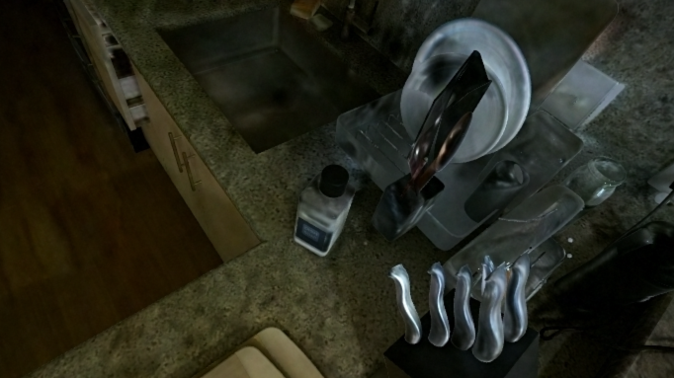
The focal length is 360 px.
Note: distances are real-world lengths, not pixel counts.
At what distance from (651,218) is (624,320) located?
0.201m

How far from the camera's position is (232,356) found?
19.31 inches

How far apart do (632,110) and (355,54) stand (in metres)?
0.656

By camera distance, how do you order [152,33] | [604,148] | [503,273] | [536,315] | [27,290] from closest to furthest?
[503,273], [536,315], [604,148], [152,33], [27,290]

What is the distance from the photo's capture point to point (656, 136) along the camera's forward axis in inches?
25.15

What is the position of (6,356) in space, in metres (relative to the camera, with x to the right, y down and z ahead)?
(-1.098, 0.557, 1.176)

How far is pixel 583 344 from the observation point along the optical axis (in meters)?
0.622

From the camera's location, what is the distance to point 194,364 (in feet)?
1.659

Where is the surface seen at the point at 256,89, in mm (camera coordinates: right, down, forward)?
(-261, -321, 1154)

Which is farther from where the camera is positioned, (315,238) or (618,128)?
(618,128)

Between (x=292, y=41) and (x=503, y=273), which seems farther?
(x=292, y=41)

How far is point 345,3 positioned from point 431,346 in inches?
39.54

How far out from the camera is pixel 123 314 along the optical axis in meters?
1.312

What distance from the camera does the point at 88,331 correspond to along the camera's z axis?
126.1 centimetres

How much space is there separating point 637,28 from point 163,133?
1251 mm

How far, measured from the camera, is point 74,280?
1.353 metres

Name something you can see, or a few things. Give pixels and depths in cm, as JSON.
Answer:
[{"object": "small dish soap bottle", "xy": [321, 216], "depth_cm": 54.4}, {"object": "knife", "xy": [412, 333], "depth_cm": 39.7}]

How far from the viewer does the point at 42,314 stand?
1268 mm
